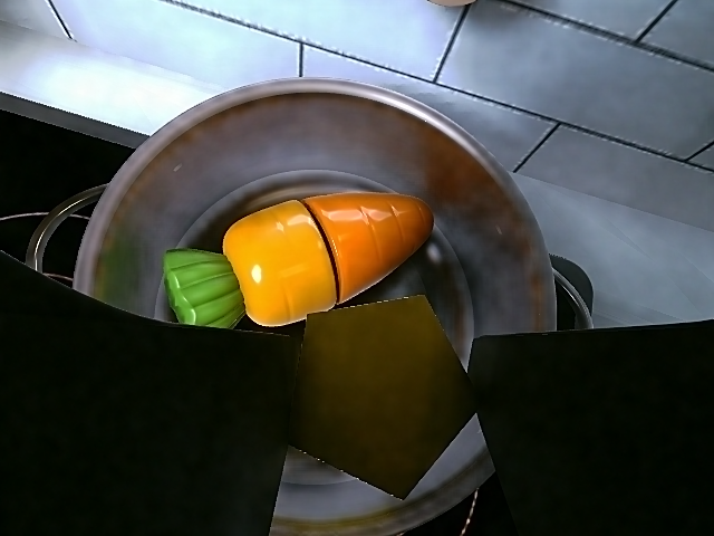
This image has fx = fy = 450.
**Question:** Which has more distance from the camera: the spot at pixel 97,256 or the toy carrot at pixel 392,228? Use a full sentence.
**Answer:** Out of the toy carrot at pixel 392,228 and the spot at pixel 97,256, the one further from the camera is the toy carrot at pixel 392,228.

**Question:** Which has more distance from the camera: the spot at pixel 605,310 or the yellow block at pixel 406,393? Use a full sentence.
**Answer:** Out of the yellow block at pixel 406,393 and the spot at pixel 605,310, the one further from the camera is the spot at pixel 605,310.

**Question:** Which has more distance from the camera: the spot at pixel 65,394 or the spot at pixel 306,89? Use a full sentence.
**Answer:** Out of the spot at pixel 306,89 and the spot at pixel 65,394, the one further from the camera is the spot at pixel 306,89.

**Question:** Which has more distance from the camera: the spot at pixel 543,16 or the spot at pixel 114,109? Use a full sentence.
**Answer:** Out of the spot at pixel 114,109 and the spot at pixel 543,16, the one further from the camera is the spot at pixel 114,109.

